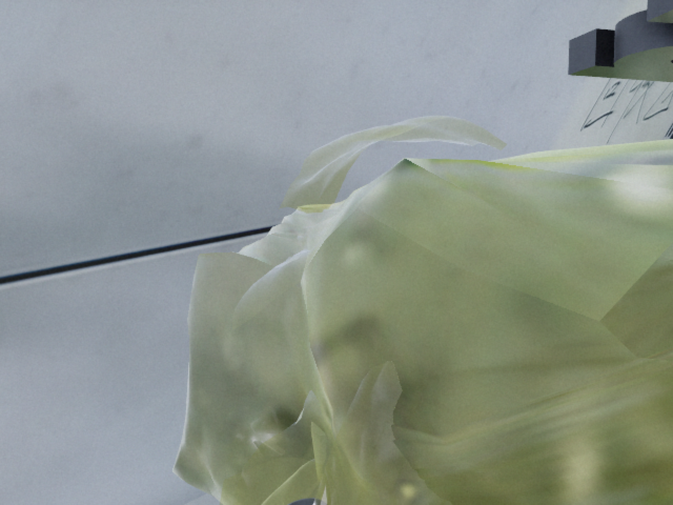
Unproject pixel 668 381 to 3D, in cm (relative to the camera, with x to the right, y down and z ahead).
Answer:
(3.8, 1.5, 7.7)

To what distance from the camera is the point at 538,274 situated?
3.62 inches

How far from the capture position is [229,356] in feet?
0.550

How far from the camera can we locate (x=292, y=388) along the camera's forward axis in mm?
156

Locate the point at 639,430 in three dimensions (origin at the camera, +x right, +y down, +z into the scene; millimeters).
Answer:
(34, 20, 76)

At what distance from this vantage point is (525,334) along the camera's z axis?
0.289 ft

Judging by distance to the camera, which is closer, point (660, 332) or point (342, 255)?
point (660, 332)

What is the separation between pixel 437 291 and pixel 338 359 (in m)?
0.020

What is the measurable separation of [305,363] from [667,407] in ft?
0.272

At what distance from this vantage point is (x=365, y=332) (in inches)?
4.21

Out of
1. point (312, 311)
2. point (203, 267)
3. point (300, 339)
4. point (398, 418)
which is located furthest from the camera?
point (203, 267)

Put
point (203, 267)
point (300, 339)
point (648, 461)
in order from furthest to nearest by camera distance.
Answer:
1. point (203, 267)
2. point (300, 339)
3. point (648, 461)

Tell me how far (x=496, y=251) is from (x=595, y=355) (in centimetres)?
2.4

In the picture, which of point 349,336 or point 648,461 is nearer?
point 648,461

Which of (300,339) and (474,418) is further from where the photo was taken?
(300,339)

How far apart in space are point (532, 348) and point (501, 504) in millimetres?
20

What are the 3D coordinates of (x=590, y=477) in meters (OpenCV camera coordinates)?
(0.029, 0.025, 0.076)

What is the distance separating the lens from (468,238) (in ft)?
0.347

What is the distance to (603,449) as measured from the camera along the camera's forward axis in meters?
0.076

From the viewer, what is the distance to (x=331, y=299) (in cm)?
11.2

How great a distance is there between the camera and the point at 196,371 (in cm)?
17.0

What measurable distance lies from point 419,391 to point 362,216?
3.2 centimetres
